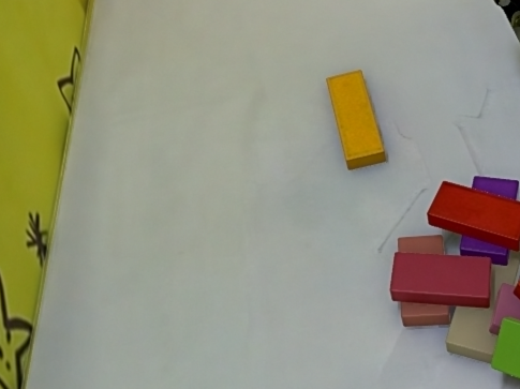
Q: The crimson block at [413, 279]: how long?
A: 0.060 m
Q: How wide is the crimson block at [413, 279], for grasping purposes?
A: 0.031 m
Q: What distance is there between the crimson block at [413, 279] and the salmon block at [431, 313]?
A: 0.023 m
